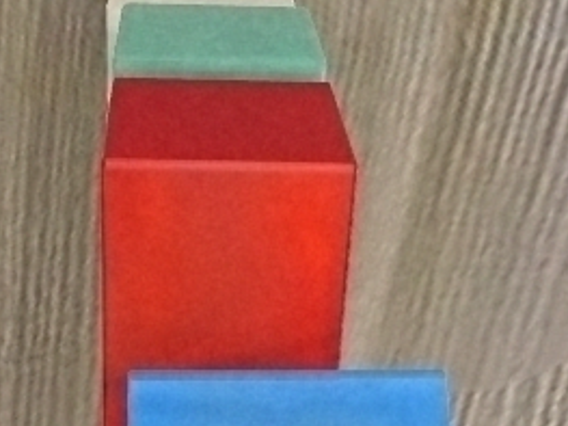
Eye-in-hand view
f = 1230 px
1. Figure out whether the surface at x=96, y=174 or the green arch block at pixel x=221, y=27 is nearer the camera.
the green arch block at pixel x=221, y=27
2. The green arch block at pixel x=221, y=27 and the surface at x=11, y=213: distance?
0.168m
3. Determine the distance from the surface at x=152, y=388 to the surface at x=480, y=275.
0.250m
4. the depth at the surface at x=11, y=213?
0.332m
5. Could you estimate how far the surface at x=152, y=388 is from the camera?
0.111m
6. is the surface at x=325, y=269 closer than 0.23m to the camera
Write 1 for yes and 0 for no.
1
